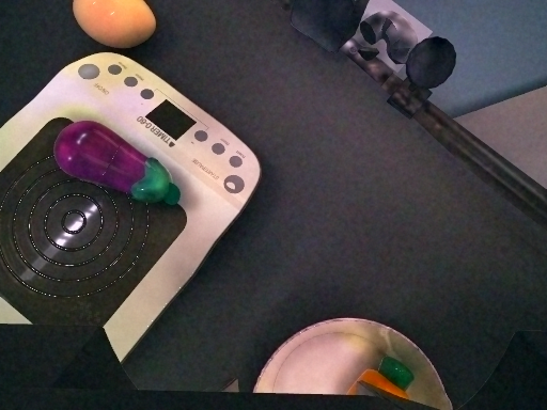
Input: Which is further off, the purple eggplant near column 142, row 178 or the spot at pixel column 130, row 68?
Output: the spot at pixel column 130, row 68
Input: Along the viewing direction, how far away is the spot at pixel column 435, row 77? Write numbers in words.
Output: ten inches
Input: Is the spot at pixel column 307, row 175 nearer the camera than the spot at pixel column 211, row 240, or is it the reverse?
Output: the spot at pixel column 211, row 240
Input: If you measured straight from the spot at pixel column 211, row 240 to the purple eggplant near column 142, row 178 with a ruler, what would you get? Write numbers in words.
Output: two inches
Input: Report the point-to-point distance between the spot at pixel column 412, row 277 and the spot at pixel column 307, row 175. Write numbers in words.
Output: four inches
Input: How far is the spot at pixel column 162, row 36 from me, looking through this camera? Write numbers in words.
Output: eleven inches
Input: More than 4 inches between the camera and the spot at pixel column 412, row 277? (Y/N)
Output: Y
